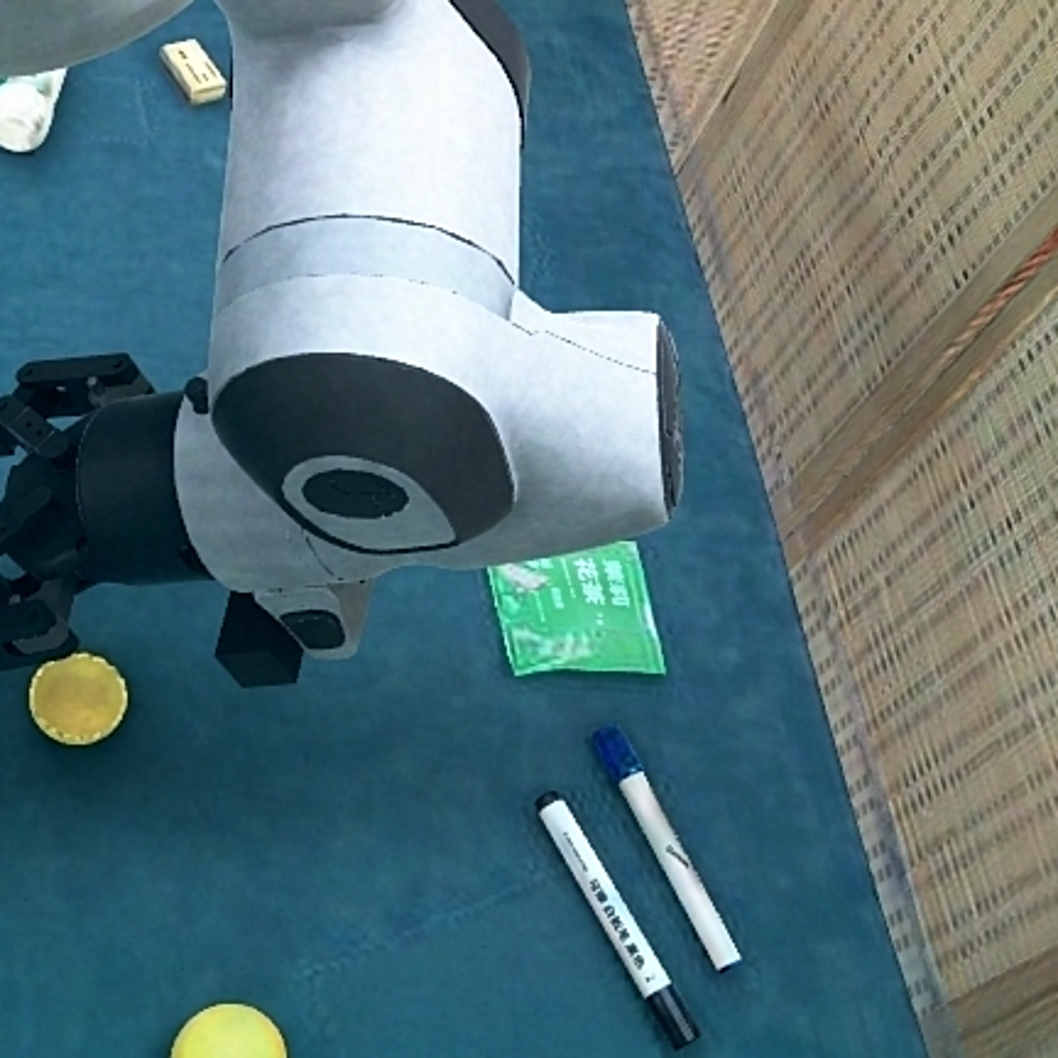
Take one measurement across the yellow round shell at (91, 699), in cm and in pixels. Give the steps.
Physical span ≈ 4.7 cm
Edges: (29, 699), (126, 699)
Span in the image = 126 - 29 = 97 px
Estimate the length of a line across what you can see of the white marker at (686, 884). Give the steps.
Physical span ≈ 11.1 cm
Edges: (629, 776), (731, 969)
Span in the image = sqrt((731 - 629)^2 + (969 - 776)^2) = 218 px
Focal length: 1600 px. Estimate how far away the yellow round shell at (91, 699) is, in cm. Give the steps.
Distance from the camera = focal length * physical span / span in the image = 1600 * 4.7 / 97 = 77.5 cm
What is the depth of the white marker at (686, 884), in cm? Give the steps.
Distance from the camera = focal length * physical span / span in the image = 1600 * 11.1 / 218 = 81.5 cm
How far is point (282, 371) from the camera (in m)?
0.457
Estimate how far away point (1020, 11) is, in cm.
127.7
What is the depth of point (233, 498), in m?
0.569
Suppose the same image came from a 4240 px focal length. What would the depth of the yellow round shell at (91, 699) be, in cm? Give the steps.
Distance from the camera = focal length * physical span / span in the image = 4240 * 4.7 / 97 = 205.4 cm
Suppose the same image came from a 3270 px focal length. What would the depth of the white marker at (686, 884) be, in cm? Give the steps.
Distance from the camera = focal length * physical span / span in the image = 3270 * 11.1 / 218 = 166.5 cm
